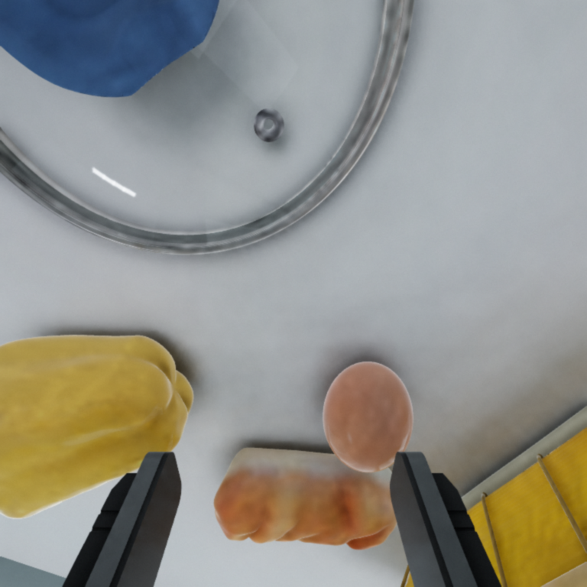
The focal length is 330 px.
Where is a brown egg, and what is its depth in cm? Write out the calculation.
Position in the image: (351, 416)
Edges: (368, 361), (368, 472)
Apparent size = 472 − 361 = 111 px
Physical size ≈ 5.2 cm
Distance from the camera = focal length × physical size ÷ apparent size = 330 × 5.2 ÷ 111 = 15.5 cm
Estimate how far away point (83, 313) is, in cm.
16.8
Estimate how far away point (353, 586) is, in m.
0.29
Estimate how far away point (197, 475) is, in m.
0.23
